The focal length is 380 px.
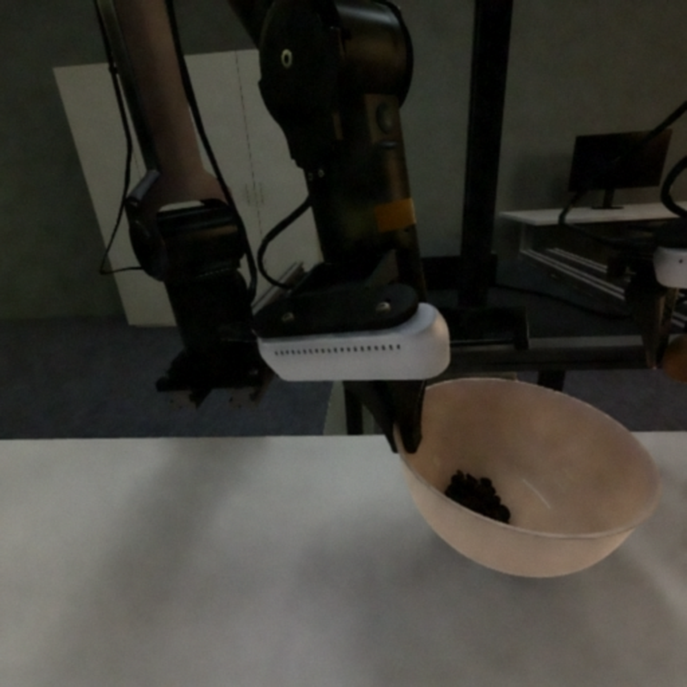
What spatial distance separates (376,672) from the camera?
20.7 centimetres

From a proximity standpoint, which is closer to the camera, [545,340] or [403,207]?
[403,207]

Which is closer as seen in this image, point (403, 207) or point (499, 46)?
point (403, 207)

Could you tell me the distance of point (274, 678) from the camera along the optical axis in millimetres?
208

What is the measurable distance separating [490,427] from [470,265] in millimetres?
226

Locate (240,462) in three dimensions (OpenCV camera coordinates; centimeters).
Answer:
(-10.1, 11.7, 37.5)

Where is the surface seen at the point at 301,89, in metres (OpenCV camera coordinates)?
(-0.020, -0.119, 0.177)

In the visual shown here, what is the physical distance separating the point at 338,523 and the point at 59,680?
0.604ft

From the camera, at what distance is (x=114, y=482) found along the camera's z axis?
0.36m

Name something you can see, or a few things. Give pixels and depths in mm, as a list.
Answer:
- pink bowl (588, 458): 261 mm

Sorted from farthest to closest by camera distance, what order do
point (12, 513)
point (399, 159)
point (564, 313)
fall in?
point (564, 313) → point (12, 513) → point (399, 159)

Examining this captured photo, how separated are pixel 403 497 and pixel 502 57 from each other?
43.4 centimetres

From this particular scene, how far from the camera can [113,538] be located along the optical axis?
11.80 inches

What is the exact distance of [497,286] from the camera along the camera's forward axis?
772 millimetres

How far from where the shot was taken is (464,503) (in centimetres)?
26.2

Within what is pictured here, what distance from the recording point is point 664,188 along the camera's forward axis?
296 millimetres

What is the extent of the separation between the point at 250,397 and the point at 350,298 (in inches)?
10.99

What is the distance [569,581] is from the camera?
0.25 m
